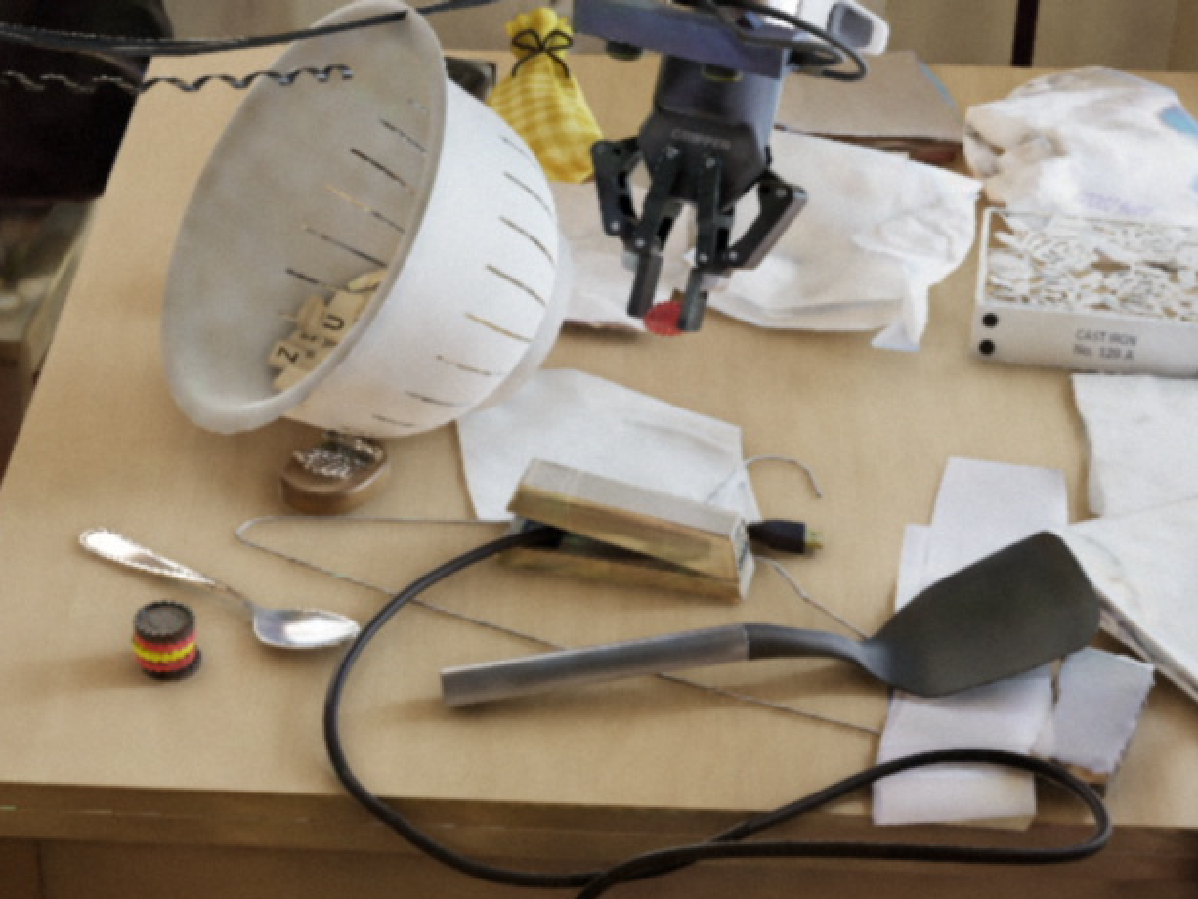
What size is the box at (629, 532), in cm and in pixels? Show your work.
True span ≈ 13.7 cm
Edge pixels: (506, 508), (752, 557)
Span in pixels = √((752 − 506)² + (557 − 508)²) = 251 px
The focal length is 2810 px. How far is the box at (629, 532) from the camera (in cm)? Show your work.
Depth = focal length × true span ÷ span in pixels = 2810 × 13.7 ÷ 251 = 153.4 cm
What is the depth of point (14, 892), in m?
1.435
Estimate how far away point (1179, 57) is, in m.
2.912
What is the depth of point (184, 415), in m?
1.682
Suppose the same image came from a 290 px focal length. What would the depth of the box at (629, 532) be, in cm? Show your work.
Depth = focal length × true span ÷ span in pixels = 290 × 13.7 ÷ 251 = 15.8 cm
